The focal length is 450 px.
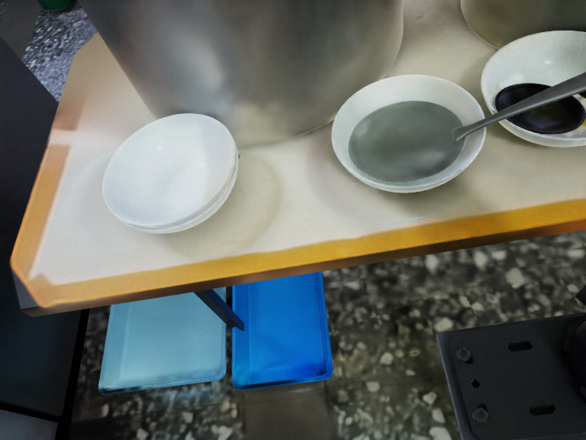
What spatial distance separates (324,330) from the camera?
102.9cm

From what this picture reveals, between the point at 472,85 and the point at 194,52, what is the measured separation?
36.4cm

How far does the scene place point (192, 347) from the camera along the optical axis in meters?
1.150

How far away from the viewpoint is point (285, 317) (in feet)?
3.740

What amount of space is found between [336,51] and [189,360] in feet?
2.849

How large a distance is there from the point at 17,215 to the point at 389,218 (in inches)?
36.42

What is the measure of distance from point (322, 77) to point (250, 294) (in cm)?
75.2

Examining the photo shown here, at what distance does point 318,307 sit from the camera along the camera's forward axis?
113.5 centimetres

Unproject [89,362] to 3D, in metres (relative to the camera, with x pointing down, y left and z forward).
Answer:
(0.377, 0.538, 1.195)

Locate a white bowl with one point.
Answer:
(187, 179)

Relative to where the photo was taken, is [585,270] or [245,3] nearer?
[245,3]

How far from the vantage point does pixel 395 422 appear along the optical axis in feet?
3.175

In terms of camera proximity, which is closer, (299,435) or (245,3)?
(245,3)

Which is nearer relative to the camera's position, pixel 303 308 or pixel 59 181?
pixel 59 181

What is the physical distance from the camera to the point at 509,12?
575mm

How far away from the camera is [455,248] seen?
510mm

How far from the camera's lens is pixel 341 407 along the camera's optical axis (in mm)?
1006

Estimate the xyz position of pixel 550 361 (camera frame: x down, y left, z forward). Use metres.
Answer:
(0.093, -0.169, 0.296)
